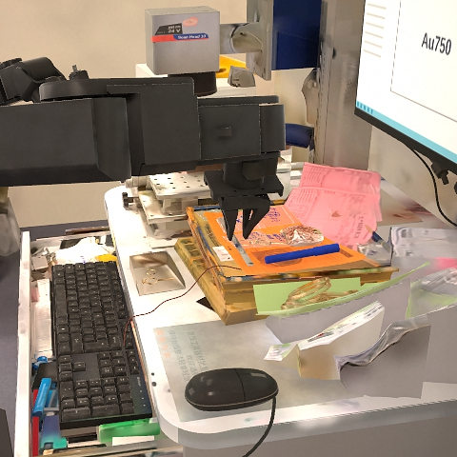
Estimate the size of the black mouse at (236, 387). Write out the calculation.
Real size: about 11.1 cm
Edge pixels: (184, 394), (276, 383)
Size in pixels = sqrt((276 - 184)^2 + (394 - 383)^2) = 93 px
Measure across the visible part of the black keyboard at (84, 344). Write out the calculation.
Real size: about 11.9 cm
Edge pixels: (55, 347), (134, 340)
Size in pixels = sqrt((134 - 55)^2 + (347 - 340)^2) = 79 px
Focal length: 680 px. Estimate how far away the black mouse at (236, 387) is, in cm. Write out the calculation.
Distance = focal length * real size / size in pixels = 680 * 11.1 / 93 = 81.2 cm
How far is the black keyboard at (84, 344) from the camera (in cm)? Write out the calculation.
Distance = focal length * real size / size in pixels = 680 * 11.9 / 79 = 102.4 cm
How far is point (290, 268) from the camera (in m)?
0.967
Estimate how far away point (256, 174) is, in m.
0.925
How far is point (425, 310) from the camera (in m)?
0.885
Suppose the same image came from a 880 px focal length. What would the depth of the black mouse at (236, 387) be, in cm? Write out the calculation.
Distance = focal length * real size / size in pixels = 880 * 11.1 / 93 = 105.0 cm
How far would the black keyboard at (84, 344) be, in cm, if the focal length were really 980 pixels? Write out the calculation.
Distance = focal length * real size / size in pixels = 980 * 11.9 / 79 = 147.6 cm
